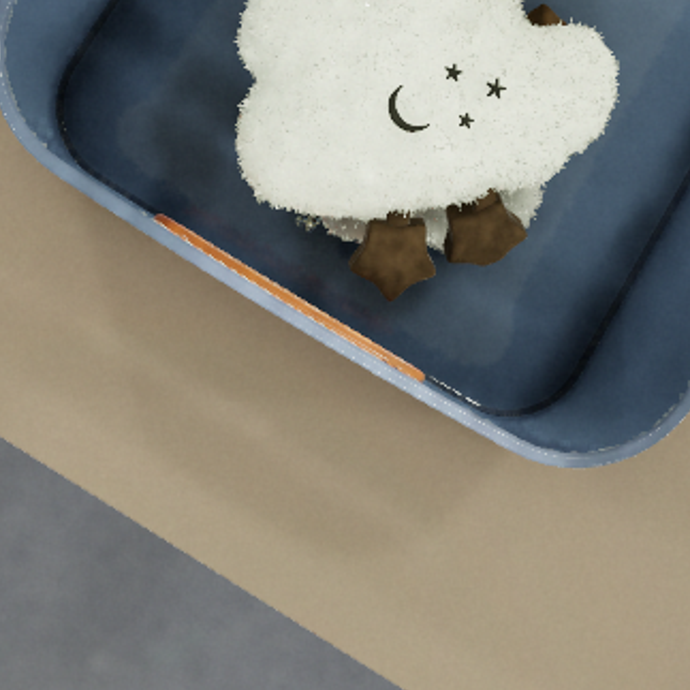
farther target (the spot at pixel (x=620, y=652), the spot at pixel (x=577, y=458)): the spot at pixel (x=620, y=652)
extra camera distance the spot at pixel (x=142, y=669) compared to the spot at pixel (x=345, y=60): 96.2 centimeters
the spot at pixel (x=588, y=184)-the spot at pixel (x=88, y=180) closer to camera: the spot at pixel (x=88, y=180)
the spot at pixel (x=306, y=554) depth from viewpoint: 43.3 centimeters
